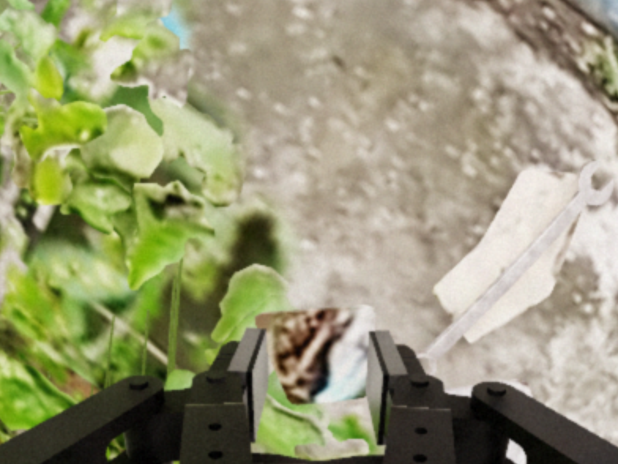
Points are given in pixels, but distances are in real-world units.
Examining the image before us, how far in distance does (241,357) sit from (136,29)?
5.87 inches

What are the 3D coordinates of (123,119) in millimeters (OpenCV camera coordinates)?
(-79, -48, 189)

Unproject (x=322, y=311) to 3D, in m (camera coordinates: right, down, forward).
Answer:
(0.004, 0.025, 0.148)

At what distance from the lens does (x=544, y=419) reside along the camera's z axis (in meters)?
0.088

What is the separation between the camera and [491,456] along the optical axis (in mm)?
99

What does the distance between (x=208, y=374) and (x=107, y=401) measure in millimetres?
25

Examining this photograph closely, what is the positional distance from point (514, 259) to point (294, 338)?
0.423 ft

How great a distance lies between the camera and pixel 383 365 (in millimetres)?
122

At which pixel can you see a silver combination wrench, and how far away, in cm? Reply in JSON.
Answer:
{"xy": [473, 318], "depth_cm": 22.1}

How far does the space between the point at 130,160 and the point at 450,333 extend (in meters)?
0.170

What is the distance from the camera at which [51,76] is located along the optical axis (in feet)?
0.526

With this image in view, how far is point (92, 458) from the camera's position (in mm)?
81

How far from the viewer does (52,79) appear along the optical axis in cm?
16.1

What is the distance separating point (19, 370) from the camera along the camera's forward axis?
13.2cm

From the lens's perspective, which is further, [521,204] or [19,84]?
[521,204]

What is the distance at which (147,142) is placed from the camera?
192 millimetres

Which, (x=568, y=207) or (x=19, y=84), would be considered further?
(x=568, y=207)

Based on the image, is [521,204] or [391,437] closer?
[391,437]

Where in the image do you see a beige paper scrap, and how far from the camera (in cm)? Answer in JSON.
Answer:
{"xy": [503, 232], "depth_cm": 21.8}
